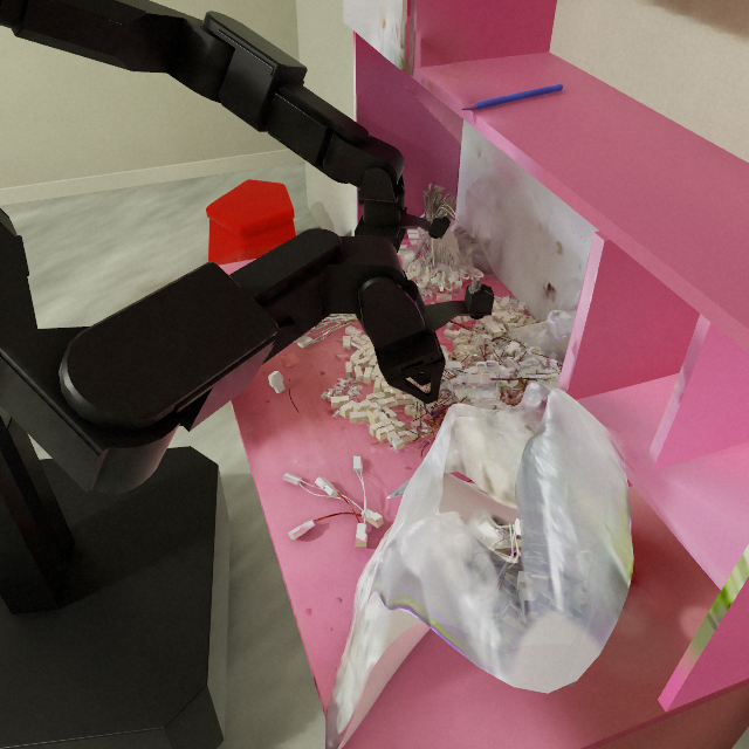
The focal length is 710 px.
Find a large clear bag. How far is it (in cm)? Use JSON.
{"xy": [568, 482], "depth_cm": 56.1}
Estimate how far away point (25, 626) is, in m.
1.222
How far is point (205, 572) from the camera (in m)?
1.306
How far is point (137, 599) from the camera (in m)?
1.263
